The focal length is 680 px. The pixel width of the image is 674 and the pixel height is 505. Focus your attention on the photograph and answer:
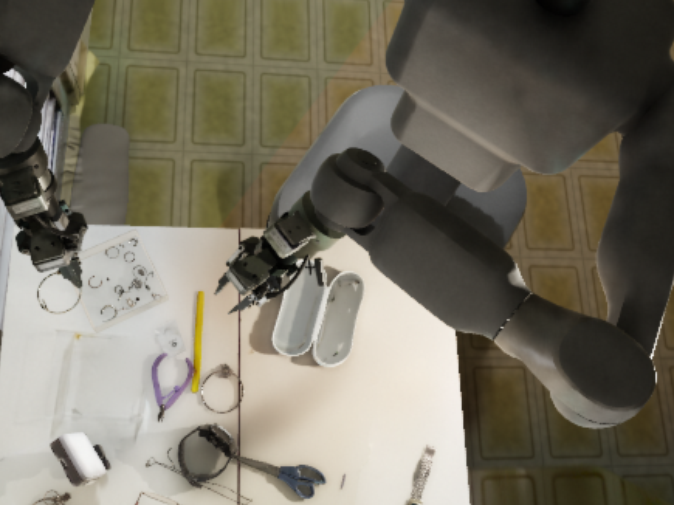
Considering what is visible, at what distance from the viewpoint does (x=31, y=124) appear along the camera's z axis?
76.8 cm

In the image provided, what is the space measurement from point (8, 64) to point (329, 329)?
0.608 m

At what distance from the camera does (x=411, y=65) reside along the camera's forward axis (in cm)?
89.5

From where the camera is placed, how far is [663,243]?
2.453ft

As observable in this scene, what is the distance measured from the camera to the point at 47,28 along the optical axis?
749 millimetres

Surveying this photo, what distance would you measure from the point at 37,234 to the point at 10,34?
0.244 metres

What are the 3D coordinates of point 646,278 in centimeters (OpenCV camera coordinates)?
(33.5, 2.8, 74.4)

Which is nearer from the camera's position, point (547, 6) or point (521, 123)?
point (547, 6)

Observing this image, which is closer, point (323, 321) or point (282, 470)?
point (282, 470)

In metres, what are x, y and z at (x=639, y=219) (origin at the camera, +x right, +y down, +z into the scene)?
(0.334, -0.037, 0.761)

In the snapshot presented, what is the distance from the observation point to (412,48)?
2.839 feet

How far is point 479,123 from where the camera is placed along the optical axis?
3.002 feet

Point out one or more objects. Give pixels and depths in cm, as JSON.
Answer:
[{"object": "blue handled scissors", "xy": [268, 468], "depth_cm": 102.6}, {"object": "led panel light", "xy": [78, 462], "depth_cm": 89.1}, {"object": "clear tray", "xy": [90, 295], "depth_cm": 106.1}, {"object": "purple handled pliers", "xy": [161, 357], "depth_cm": 104.6}]

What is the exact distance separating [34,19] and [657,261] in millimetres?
728

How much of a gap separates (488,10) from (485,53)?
5.0cm

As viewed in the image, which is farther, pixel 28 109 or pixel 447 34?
pixel 447 34

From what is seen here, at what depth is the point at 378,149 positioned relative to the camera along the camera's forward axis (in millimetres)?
1767

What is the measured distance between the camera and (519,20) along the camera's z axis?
0.768 m
